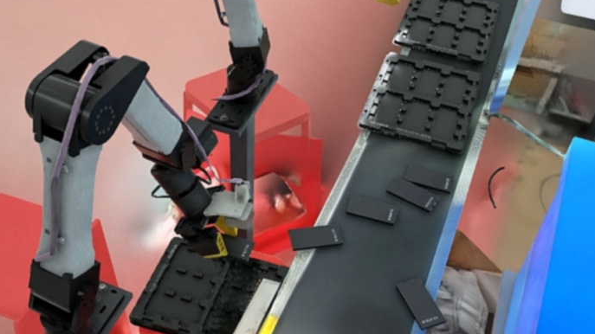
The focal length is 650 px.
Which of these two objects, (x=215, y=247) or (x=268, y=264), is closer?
(x=215, y=247)

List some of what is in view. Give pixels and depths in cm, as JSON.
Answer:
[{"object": "black tray", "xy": [432, 89], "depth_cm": 145.1}]

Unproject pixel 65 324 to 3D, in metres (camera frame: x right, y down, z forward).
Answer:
(-0.319, 0.216, 0.884)

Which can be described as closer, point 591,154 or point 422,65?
point 591,154

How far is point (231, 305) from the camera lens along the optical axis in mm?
1282

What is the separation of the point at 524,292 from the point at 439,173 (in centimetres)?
26.9

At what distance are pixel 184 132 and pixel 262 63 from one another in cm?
33.3

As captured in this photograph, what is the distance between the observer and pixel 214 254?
111.4cm

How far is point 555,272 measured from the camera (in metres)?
0.945

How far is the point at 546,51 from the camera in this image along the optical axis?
2.573m

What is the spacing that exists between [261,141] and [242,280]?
453mm

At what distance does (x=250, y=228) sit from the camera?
1677 mm

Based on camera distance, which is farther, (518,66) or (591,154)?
(518,66)

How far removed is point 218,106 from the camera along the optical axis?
4.396 ft

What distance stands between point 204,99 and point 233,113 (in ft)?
1.321

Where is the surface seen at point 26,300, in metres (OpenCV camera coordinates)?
(-0.540, 0.266, 1.283)

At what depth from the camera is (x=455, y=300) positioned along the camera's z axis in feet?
5.065

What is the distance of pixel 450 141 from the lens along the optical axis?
132.4 centimetres
